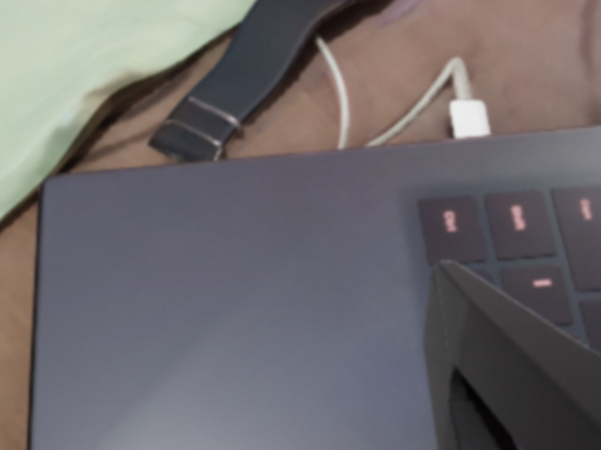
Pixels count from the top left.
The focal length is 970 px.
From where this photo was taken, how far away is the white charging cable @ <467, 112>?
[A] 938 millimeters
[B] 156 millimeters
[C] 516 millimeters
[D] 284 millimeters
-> D
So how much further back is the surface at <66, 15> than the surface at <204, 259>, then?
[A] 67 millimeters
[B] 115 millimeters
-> A
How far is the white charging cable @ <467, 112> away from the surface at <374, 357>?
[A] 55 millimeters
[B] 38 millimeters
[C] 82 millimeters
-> C
